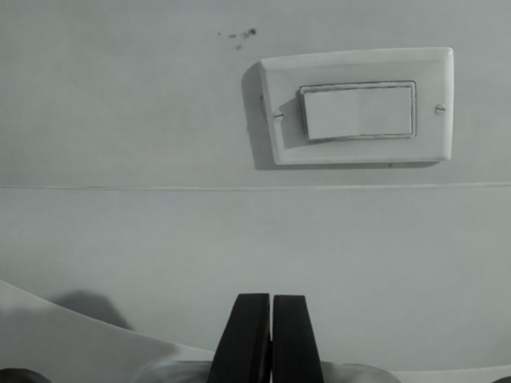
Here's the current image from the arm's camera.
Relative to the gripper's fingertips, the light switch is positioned 2.4 inches to the right, 2.7 inches up and 4.4 inches forward.
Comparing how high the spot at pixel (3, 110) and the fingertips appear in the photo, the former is higher.
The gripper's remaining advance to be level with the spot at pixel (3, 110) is 8.2 inches.
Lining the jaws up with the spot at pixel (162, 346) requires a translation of 1.6 inches to the left and 1.1 inches down.
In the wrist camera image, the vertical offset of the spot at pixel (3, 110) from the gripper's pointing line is 4.1 inches up.
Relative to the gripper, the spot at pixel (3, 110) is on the left.
